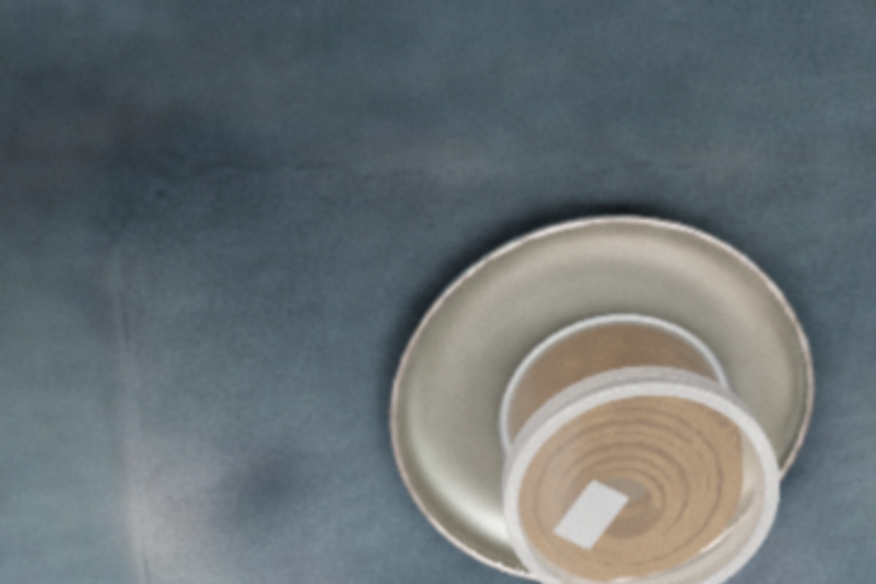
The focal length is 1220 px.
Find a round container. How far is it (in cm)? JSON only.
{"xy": [623, 435], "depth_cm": 35.1}
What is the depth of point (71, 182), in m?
0.371
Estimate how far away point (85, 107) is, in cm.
36.0
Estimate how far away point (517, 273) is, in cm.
38.2
